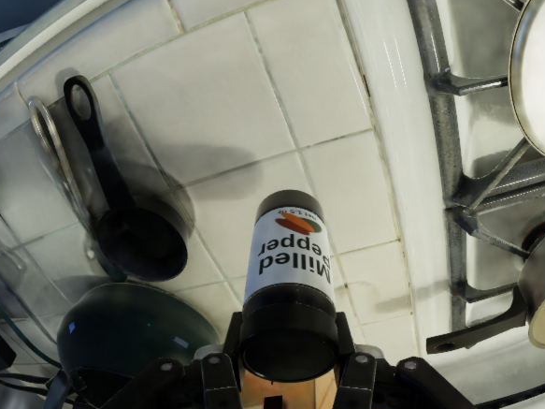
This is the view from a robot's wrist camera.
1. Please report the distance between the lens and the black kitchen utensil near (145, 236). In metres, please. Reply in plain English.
It's 0.331 m away.
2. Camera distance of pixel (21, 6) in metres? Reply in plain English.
Roughly 0.996 m from the viewpoint.
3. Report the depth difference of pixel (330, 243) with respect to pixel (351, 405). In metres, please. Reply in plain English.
Estimated 0.225 m.
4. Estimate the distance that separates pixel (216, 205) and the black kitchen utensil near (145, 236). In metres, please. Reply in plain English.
~0.081 m
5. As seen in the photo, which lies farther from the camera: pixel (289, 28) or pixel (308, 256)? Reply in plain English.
Pixel (289, 28) is further away.
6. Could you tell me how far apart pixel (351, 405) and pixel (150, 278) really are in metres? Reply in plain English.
About 0.268 m, straight-line.
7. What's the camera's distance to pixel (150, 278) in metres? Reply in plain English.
I'd estimate 0.329 m.
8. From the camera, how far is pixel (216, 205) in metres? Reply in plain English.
0.309 m from the camera.
